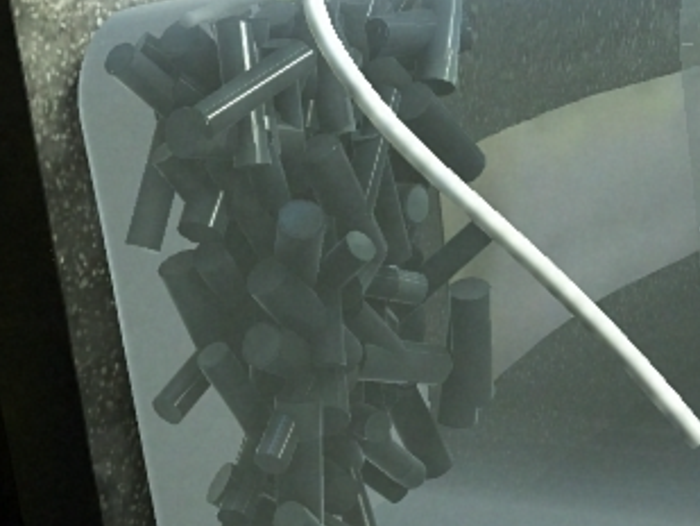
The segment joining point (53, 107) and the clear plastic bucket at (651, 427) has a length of 19.7 cm.
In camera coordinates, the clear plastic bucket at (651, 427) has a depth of 43.8 cm.
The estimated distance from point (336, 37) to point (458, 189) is 5.8 cm.
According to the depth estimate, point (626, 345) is 40.8 cm from the camera.
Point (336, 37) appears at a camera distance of 45.1 cm.
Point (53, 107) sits 52.3 cm from the camera.
